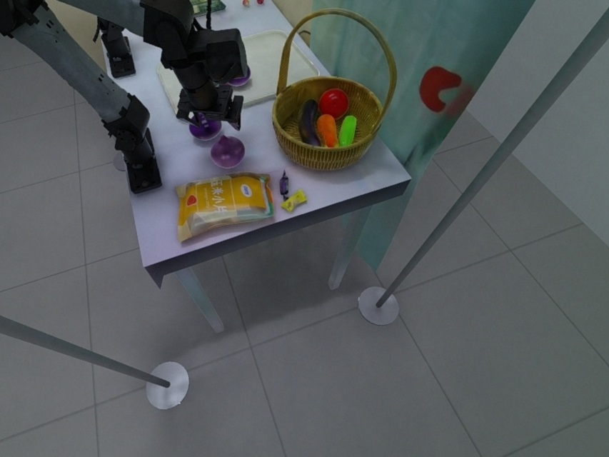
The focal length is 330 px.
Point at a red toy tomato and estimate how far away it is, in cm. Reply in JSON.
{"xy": [330, 99], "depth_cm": 78.4}
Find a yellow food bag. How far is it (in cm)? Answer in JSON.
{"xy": [223, 197], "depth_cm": 67.7}
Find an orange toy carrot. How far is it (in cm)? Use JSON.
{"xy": [328, 125], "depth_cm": 76.1}
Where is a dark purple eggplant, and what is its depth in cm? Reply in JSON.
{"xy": [308, 131], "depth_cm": 75.7}
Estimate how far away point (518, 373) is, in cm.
118.0
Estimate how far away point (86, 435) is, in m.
1.14
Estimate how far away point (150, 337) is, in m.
1.31
